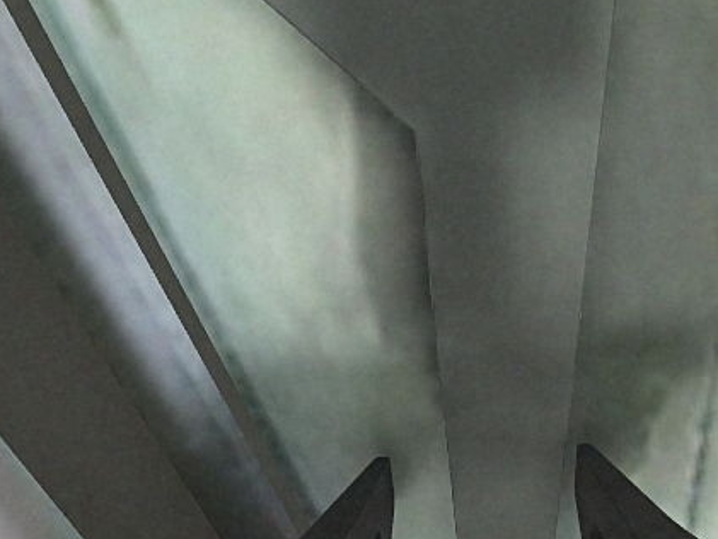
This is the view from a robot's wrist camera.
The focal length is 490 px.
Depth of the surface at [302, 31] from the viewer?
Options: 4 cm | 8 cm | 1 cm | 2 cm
8 cm

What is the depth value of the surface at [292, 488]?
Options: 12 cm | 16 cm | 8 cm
12 cm

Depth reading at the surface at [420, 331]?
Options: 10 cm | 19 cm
10 cm

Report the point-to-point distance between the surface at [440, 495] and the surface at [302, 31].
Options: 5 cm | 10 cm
10 cm

